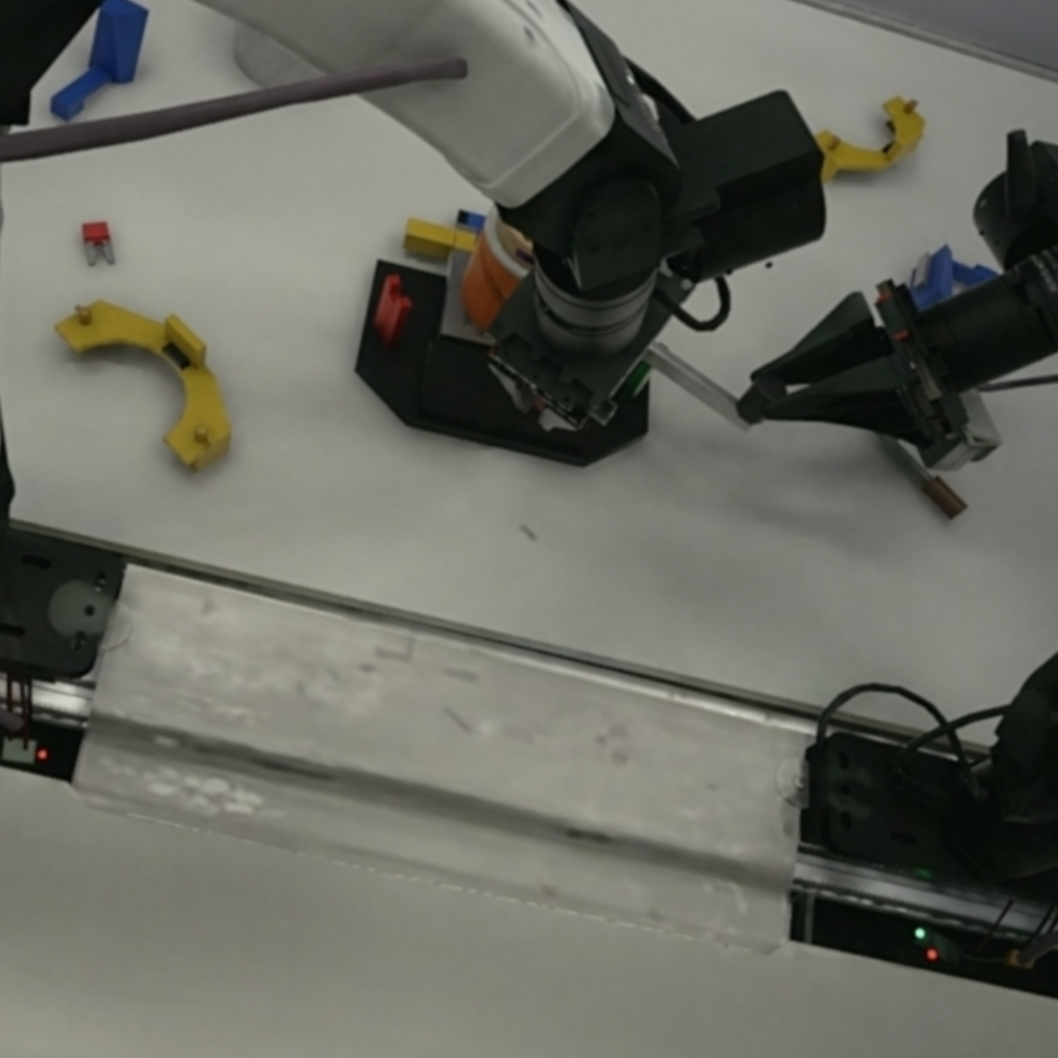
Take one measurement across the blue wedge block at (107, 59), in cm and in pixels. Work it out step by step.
Physical span ≈ 8.5 cm
Edge pixels: (79, 112), (138, 4)
Apparent span = √((138 − 79)² + (112 − 4)²) = 123 px
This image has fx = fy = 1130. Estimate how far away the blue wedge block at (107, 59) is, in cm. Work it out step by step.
Distance from the camera = focal length × physical span / apparent span = 1130 × 8.5 / 123 = 78.1 cm
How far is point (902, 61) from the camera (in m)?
1.048
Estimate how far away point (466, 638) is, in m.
0.696
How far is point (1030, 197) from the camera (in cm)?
66.9
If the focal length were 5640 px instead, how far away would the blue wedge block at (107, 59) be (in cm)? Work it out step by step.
Distance from the camera = focal length × physical span / apparent span = 5640 × 8.5 / 123 = 389.8 cm
